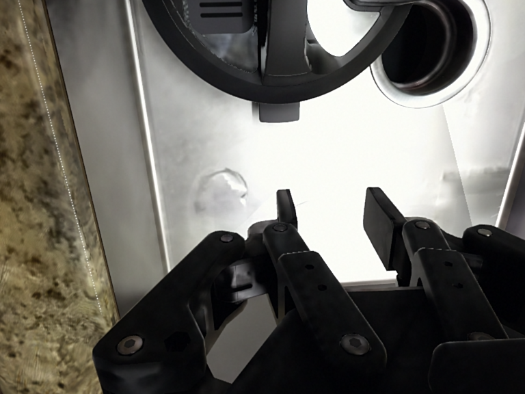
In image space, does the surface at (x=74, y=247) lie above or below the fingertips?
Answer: below
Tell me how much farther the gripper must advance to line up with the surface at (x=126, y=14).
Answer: 7.3 in
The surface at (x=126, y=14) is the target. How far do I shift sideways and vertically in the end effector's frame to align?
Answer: left 5.7 in, up 3.6 in
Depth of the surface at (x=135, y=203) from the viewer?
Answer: 12.4 in
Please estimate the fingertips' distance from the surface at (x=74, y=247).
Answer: 6.1 in
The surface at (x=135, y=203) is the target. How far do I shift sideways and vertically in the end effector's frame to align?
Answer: left 5.6 in, down 2.3 in
